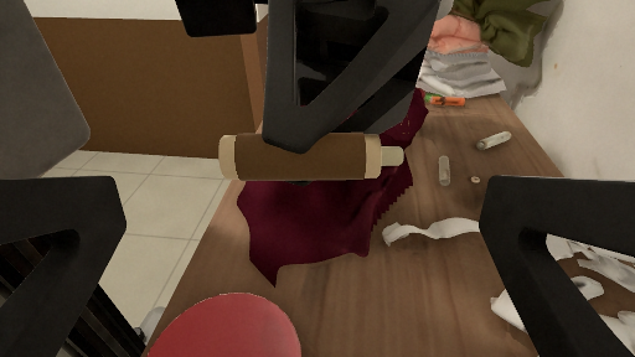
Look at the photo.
The z-distance from the camera to the spot at (346, 52) is 17.3 centimetres.
The camera sees the white thread spool at (491, 140) at a depth of 46.6 centimetres.
The estimated distance from the whitish cylinder at (443, 170) to the grey folded cloth at (449, 68) is 27.2 centimetres.
The brown thread spool at (326, 161) lies at roughly 9.8 centimetres from the camera.
The grey folded cloth at (449, 68) appears at a camera distance of 58.5 centimetres.
Between the spot at (199, 353) and the white thread spool at (491, 140), the distance is 45.6 centimetres.
The whitish cylinder at (443, 170) is farther from the camera than the spot at (290, 10) by 29.5 centimetres.
